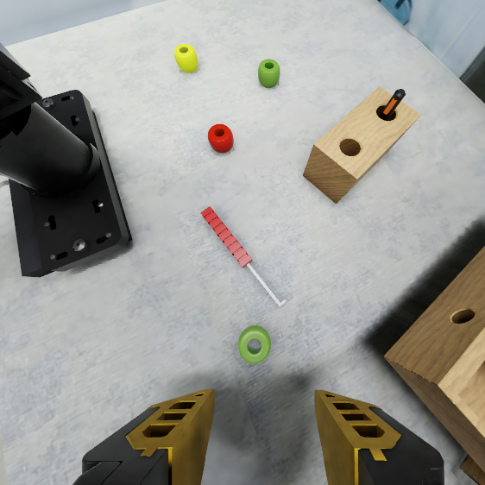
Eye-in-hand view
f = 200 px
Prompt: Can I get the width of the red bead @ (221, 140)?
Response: 28 millimetres

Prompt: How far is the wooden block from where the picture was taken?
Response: 177 millimetres

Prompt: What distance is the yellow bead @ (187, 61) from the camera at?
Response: 249 millimetres

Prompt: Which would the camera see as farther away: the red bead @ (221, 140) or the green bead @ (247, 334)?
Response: the red bead

